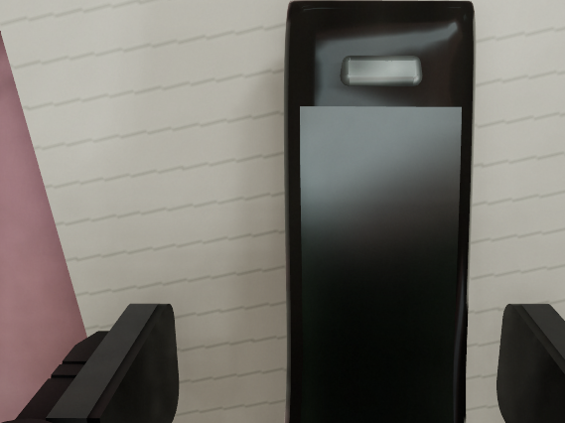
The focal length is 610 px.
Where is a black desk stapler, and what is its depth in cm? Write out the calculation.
Position in the image: (401, 135)
Edge pixels: (285, 230), (471, 231)
Span in pixels = √((471 − 285)² + (231 − 230)²) = 186 px
True span ≈ 2.5 cm
Depth = focal length × true span / span in pixels = 610 × 2.5 / 186 = 8.2 cm
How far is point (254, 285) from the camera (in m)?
0.13
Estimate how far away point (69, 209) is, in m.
0.13
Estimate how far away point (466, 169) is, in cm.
8.2
